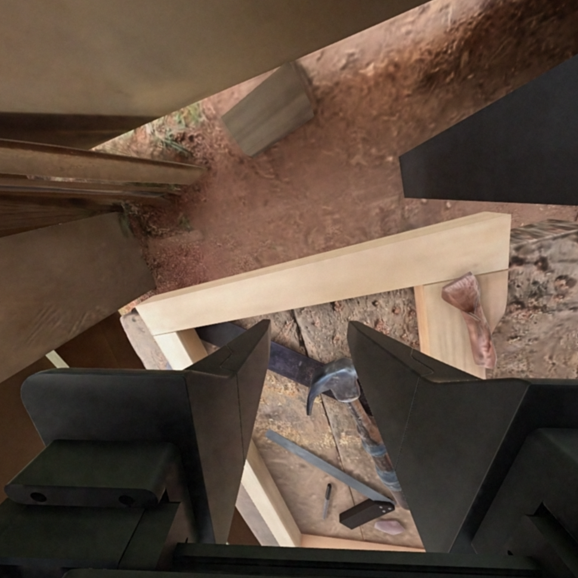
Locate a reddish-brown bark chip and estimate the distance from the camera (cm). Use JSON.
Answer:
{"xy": [469, 300], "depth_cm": 18.4}

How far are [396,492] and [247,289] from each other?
38.7cm

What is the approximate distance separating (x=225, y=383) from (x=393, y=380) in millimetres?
51

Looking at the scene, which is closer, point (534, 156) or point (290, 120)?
point (534, 156)

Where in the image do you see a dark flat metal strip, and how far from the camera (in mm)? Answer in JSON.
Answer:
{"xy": [287, 368], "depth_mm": 307}

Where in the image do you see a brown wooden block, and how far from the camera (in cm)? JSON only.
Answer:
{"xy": [272, 123], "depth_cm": 68.4}

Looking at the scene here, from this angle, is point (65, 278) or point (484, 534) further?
point (65, 278)

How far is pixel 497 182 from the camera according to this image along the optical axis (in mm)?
345

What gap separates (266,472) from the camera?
41.0 centimetres

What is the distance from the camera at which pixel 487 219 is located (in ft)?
0.56

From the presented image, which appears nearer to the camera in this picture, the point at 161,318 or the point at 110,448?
the point at 110,448

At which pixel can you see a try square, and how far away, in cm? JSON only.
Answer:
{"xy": [364, 509], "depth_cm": 39.7}

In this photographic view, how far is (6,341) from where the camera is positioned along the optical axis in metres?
0.67

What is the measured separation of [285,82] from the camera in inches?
25.20

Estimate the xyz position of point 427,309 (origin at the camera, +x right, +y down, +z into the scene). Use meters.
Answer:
(0.130, 0.020, 0.206)

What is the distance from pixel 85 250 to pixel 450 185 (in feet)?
4.09

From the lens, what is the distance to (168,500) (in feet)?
0.12

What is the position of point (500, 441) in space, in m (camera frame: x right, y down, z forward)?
(0.036, 0.026, 0.038)

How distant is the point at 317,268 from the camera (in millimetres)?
209

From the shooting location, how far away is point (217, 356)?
0.213 ft
